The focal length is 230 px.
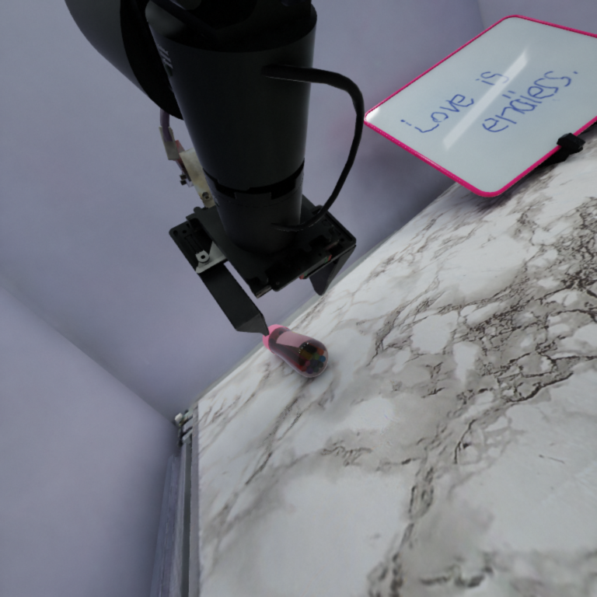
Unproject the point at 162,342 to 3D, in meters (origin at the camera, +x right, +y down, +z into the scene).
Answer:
(-0.228, 0.074, 0.383)

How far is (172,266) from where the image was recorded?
0.380 m

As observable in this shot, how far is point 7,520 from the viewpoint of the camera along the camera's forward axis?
151 millimetres

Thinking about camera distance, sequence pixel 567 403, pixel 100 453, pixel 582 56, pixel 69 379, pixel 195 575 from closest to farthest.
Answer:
pixel 567 403 → pixel 195 575 → pixel 100 453 → pixel 69 379 → pixel 582 56

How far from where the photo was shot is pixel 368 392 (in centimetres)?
20.6

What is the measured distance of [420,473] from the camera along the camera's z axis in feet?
0.449

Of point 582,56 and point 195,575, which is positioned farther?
point 582,56

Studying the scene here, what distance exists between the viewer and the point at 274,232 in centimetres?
14.3

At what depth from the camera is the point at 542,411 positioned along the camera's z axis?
0.129 metres

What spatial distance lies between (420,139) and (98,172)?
53.1 cm

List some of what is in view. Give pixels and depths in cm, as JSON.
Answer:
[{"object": "small bottle", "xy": [308, 359], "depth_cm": 25.2}, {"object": "white board", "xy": [487, 81], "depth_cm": 43.4}]

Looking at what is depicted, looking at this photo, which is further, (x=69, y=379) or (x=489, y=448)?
(x=69, y=379)

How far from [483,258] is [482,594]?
28.6cm

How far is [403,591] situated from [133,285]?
0.431 m

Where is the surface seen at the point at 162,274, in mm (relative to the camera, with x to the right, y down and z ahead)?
(-225, -39, 375)

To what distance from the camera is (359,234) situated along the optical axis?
0.529m

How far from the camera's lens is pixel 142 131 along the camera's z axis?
349mm

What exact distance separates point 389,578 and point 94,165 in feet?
1.713
